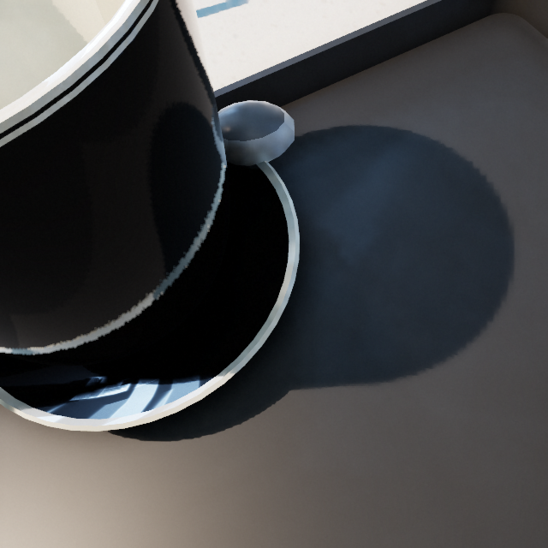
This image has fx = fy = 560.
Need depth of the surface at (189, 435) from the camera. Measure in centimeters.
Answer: 15 centimeters
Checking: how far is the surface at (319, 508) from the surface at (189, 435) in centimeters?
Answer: 4 centimeters
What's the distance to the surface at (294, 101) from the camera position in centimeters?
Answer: 20 centimeters
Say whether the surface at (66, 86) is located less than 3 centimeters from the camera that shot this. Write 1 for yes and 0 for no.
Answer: 0
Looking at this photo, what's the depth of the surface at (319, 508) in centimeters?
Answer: 14 centimeters
